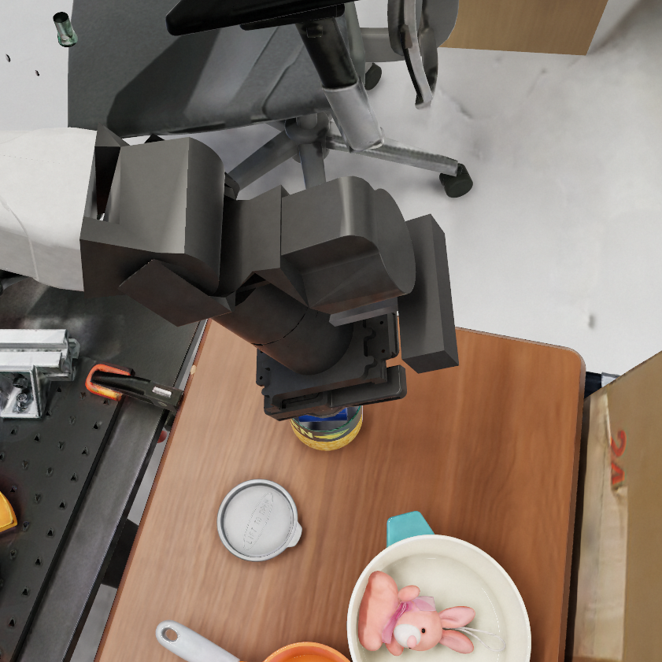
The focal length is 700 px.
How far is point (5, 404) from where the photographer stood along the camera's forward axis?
66.1 centimetres

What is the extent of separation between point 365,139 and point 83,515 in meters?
0.73

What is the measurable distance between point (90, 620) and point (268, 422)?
861mm

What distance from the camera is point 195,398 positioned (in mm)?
629

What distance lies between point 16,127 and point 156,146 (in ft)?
5.42

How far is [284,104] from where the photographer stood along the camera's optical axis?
1095mm

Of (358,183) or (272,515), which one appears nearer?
(358,183)

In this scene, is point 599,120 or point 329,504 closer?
point 329,504

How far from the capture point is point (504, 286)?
1516 millimetres

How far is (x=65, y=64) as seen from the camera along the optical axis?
184.3cm

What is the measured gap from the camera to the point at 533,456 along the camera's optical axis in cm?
59.9

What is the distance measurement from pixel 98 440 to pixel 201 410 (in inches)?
4.35

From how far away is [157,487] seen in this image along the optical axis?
1.953 feet

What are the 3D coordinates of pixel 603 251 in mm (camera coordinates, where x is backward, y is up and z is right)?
(-1545, 173, 591)

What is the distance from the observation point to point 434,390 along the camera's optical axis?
2.052ft

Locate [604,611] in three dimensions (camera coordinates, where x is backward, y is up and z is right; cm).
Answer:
(-54.9, -21.4, 20.8)
